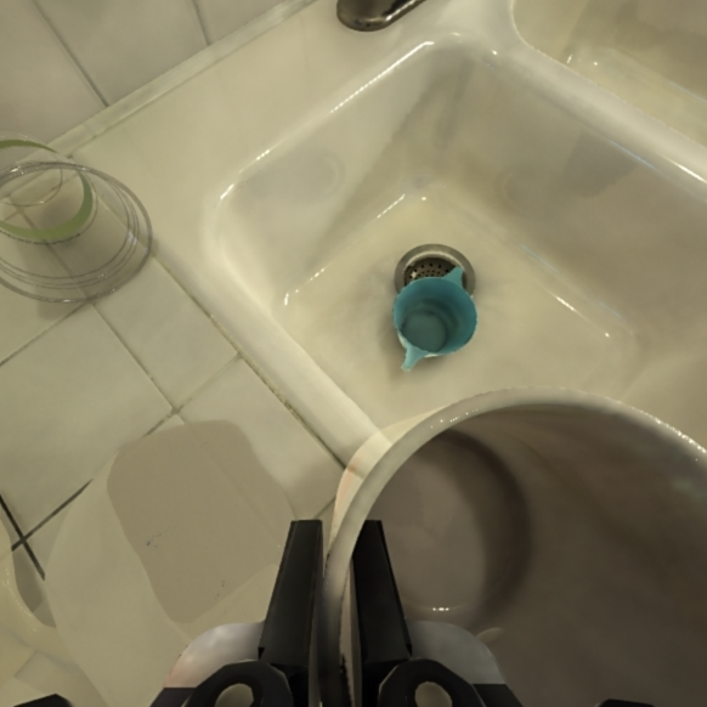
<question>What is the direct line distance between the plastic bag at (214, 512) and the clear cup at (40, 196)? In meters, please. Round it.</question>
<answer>About 0.28 m</answer>
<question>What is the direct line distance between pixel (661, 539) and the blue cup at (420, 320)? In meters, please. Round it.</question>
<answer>About 0.39 m</answer>
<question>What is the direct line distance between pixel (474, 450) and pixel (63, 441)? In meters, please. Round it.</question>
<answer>About 0.25 m</answer>
